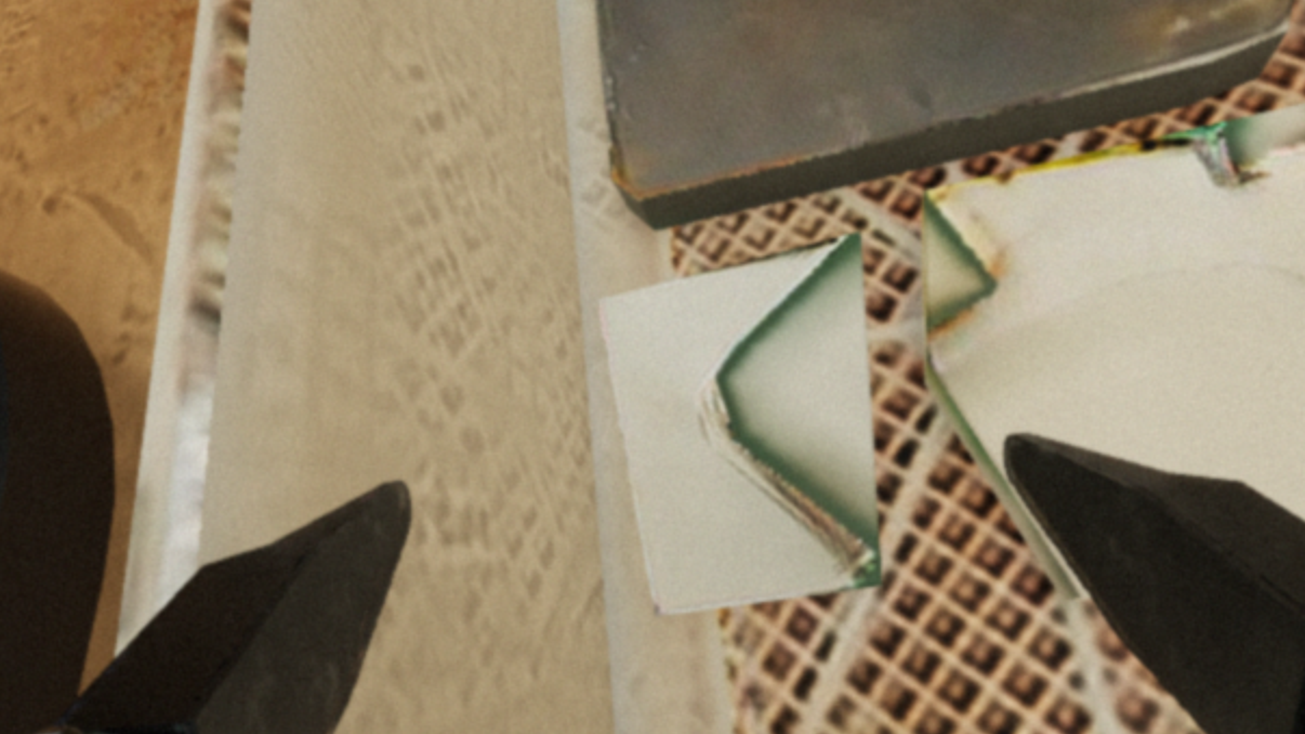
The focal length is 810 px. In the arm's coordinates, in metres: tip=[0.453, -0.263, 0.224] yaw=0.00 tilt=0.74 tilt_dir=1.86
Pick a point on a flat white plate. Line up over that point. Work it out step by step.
Flat white plate: pixel (734, 481)
Where the gripper would land: (800, 554)
Offset right in the picture ≈ -0.019 m
Offset up in the picture ≈ 0.026 m
Picture right, in the arm's axes = (cos(yaw), sin(yaw)) = (cos(0.00), sin(0.00)) = (1.000, 0.000)
Picture up, in the arm's axes = (-sin(yaw), cos(yaw)) = (0.000, 1.000)
Move = offset right × picture right + offset up × picture up = -0.019 × (1.000, 0.000) + 0.026 × (0.000, 1.000) = (-0.019, 0.026) m
New position = tip + move = (0.453, -0.263) + (-0.019, 0.026) = (0.434, -0.237) m
Length of the move = √((-0.019)² + 0.026²) = 0.032 m
Already lined up (within 0.02 m)? 0.032 ≥ 0.02, so no
